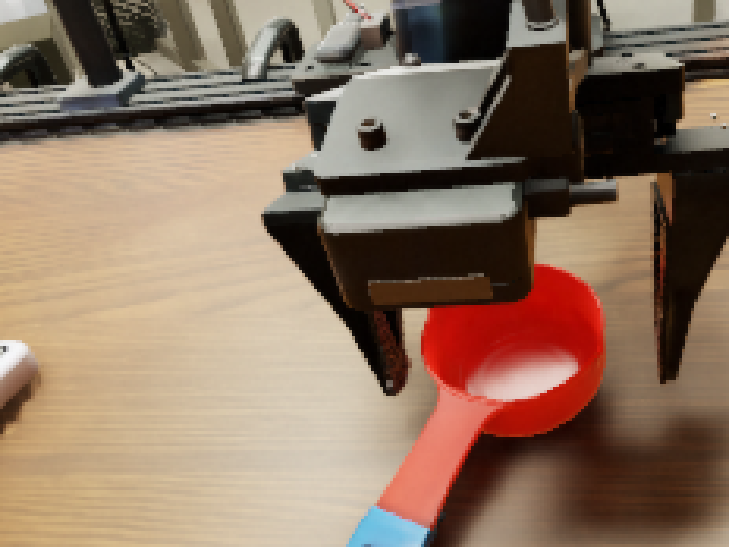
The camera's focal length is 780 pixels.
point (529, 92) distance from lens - 13.7 cm
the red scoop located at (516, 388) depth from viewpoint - 27.9 cm
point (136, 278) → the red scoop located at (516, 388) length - 21.5 cm
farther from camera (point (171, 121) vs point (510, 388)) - point (171, 121)
